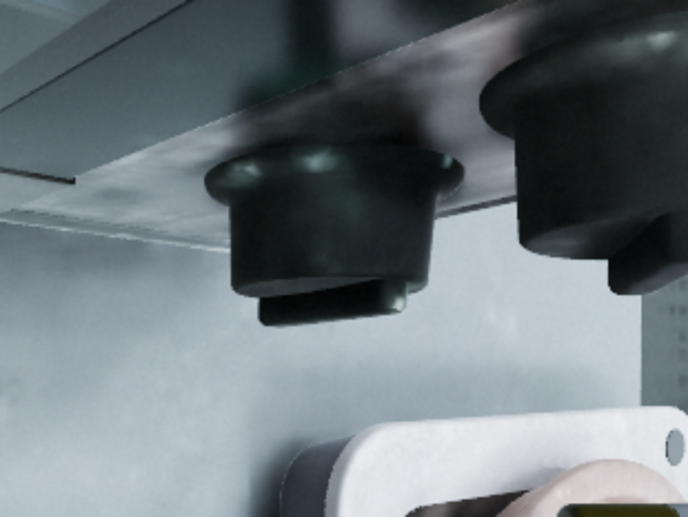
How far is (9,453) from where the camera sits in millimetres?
184

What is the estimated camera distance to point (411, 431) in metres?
0.223

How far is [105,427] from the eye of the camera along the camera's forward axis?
201mm

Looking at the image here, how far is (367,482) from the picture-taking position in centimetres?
21.2

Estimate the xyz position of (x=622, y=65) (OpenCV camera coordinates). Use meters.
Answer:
(0.028, -0.020, 0.101)

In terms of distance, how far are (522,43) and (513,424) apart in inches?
6.57

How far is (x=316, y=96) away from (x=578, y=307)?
0.796 feet

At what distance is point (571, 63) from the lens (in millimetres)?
102

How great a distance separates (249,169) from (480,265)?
172mm

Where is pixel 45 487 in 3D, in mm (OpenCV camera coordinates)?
(-64, 49, 189)

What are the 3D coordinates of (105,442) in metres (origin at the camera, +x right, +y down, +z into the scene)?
(-0.054, 0.041, 0.200)

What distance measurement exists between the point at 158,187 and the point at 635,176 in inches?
3.25

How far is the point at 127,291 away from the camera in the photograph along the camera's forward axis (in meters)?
0.207

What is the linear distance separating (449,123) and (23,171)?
6.4 cm

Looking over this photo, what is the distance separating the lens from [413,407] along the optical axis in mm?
275

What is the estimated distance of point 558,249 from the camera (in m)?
0.119

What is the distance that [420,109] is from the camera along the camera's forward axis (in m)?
0.121
